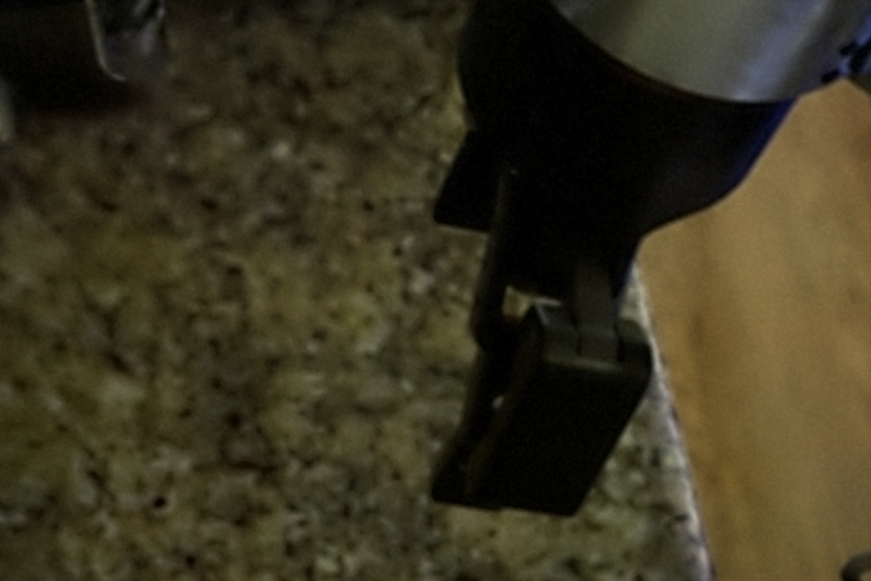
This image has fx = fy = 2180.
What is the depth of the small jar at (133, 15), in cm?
97.2
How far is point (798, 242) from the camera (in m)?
2.100
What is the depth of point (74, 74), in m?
1.003
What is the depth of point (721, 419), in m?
1.992
